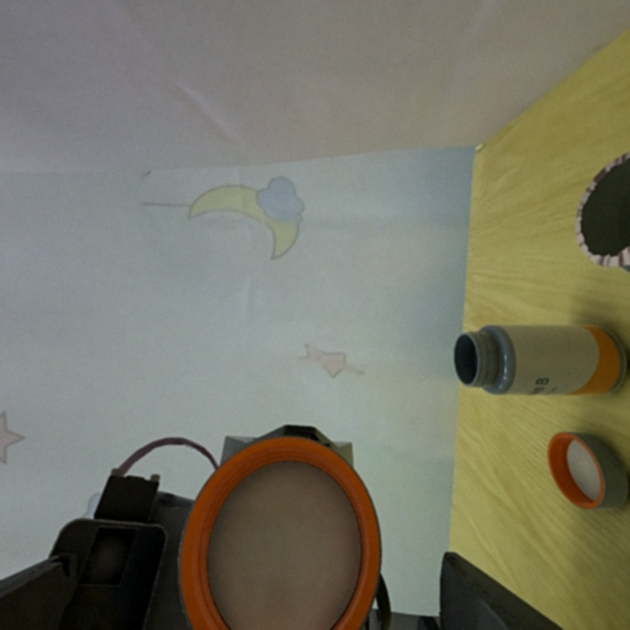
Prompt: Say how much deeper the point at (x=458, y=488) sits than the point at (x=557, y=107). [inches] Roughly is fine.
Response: 7

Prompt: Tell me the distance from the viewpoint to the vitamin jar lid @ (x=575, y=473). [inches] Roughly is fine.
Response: 10

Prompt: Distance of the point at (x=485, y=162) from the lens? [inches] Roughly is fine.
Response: 15

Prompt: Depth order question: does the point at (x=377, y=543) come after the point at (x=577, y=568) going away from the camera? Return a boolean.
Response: false

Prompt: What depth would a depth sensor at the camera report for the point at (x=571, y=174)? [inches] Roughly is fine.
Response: 10

